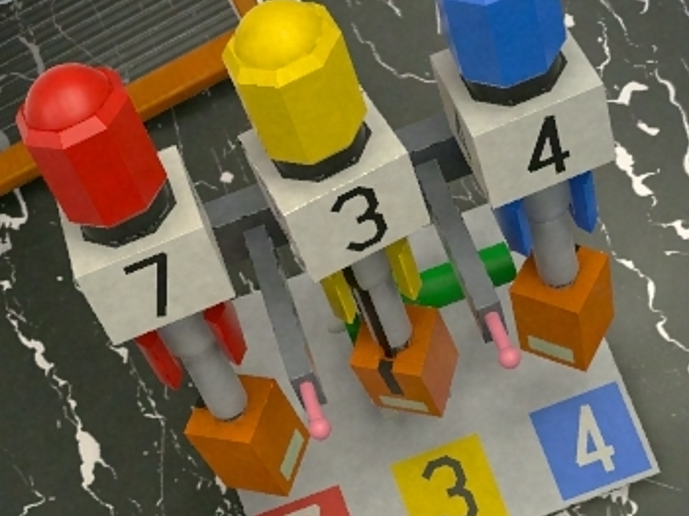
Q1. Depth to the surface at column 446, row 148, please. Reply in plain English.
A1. The camera depth at the surface at column 446, row 148 is 536 mm.

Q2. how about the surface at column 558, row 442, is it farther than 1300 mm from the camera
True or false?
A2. false

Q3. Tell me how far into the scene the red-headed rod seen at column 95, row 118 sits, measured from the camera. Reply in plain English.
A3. The red-headed rod seen at column 95, row 118 sits 435 mm from the camera.

